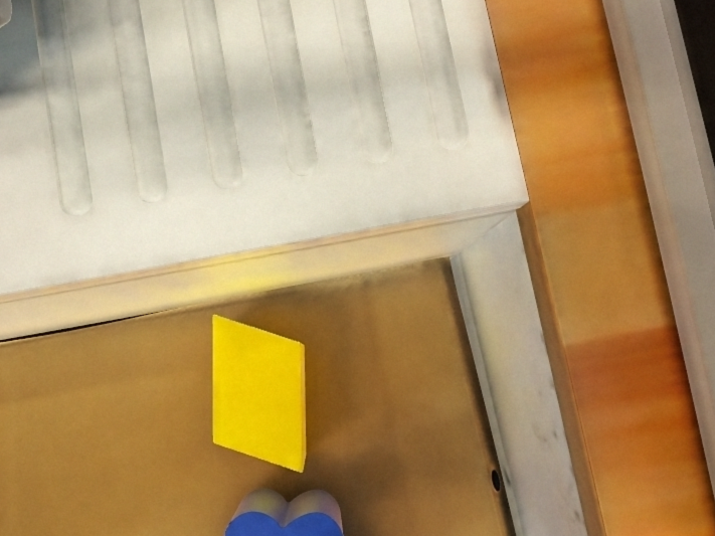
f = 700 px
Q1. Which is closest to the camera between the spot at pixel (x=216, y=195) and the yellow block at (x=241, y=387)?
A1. the spot at pixel (x=216, y=195)

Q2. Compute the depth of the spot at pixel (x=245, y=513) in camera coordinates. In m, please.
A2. 0.207m

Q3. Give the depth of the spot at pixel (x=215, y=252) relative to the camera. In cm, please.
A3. 16.4cm

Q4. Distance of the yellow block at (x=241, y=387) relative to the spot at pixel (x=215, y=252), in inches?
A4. 2.4in

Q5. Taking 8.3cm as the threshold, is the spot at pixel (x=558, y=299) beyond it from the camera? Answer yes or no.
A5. yes

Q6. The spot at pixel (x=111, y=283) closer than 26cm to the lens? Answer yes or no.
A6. yes

